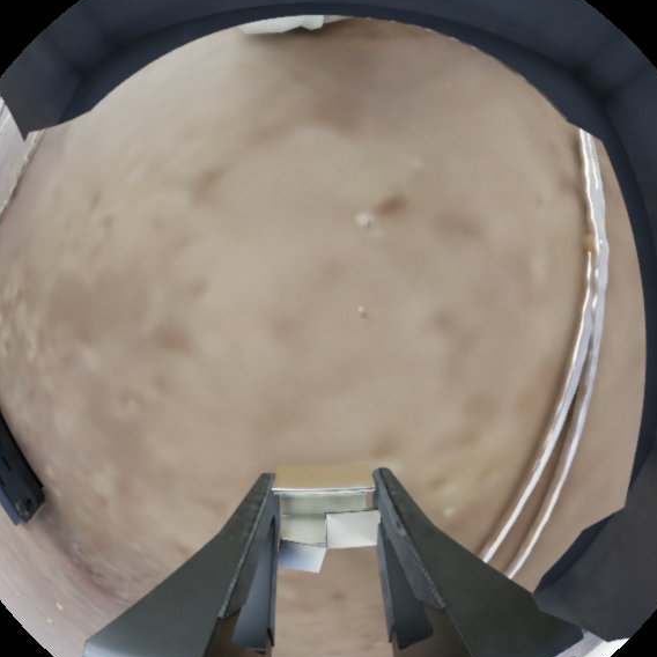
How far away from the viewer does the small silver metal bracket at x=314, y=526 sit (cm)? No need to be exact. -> approximately 9 cm
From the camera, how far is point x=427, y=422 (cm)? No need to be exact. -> approximately 13 cm
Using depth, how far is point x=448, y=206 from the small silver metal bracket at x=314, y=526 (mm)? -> approximately 149 mm
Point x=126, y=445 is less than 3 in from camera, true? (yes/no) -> no
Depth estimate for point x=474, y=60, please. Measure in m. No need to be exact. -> approximately 0.12 m
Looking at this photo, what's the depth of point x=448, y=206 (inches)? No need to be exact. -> approximately 5 in
